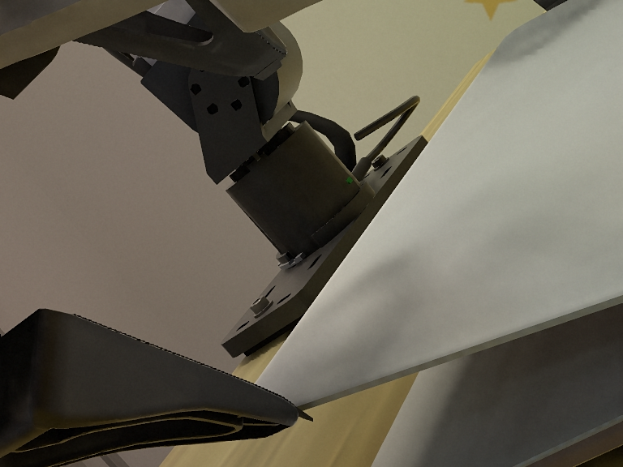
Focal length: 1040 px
Operator: Tell which is farther away: pixel (348,203) or pixel (511,398).
Robot: pixel (348,203)
Operator: What distance separates pixel (236,3) from the camera? Report lengths in centimeters.
Robot: around 15.1 centimeters
Operator: Give me the depth of pixel (210,53). Report lengths in centimeters.
Robot: around 26.7 centimeters
Operator: Compare the depth of pixel (397,158) and pixel (557,416). Which is farther?
Robot: pixel (397,158)
